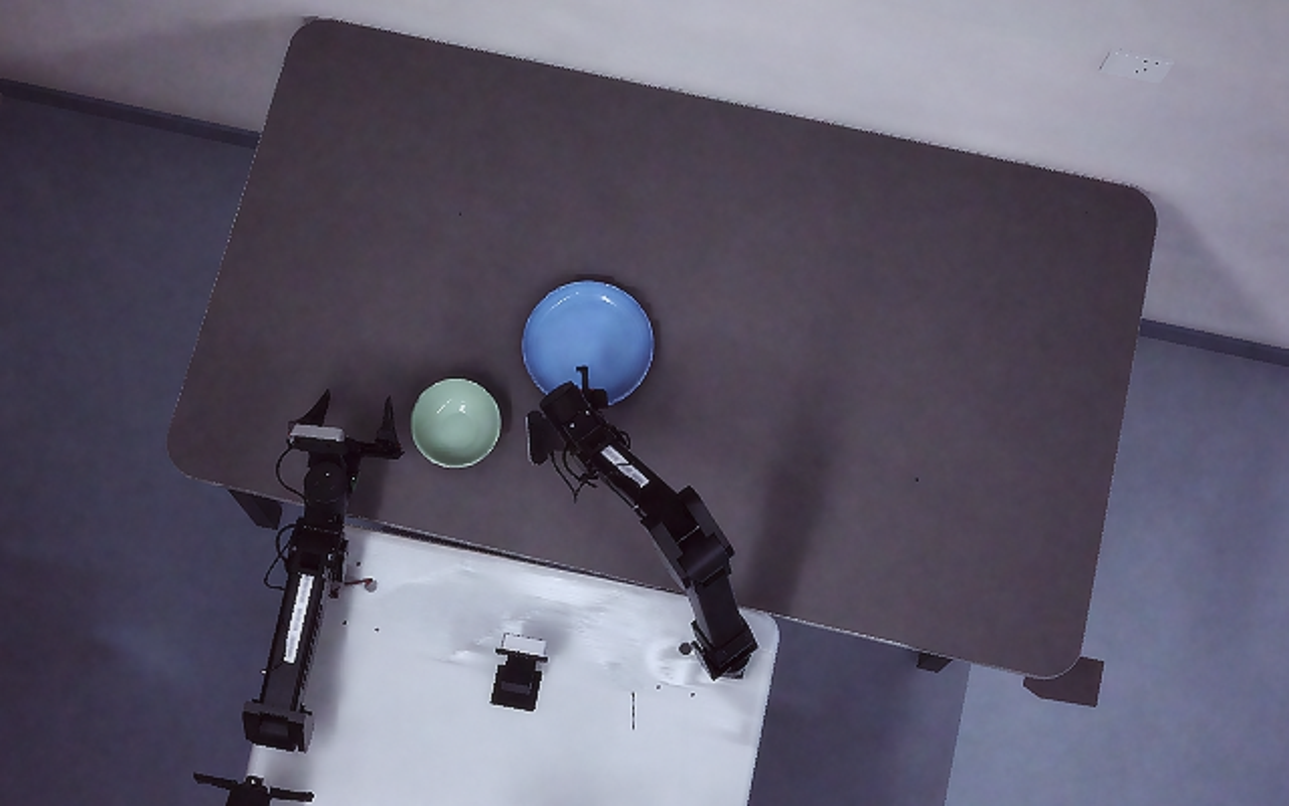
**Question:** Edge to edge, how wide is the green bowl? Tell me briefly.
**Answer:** Roughly 0.13m.

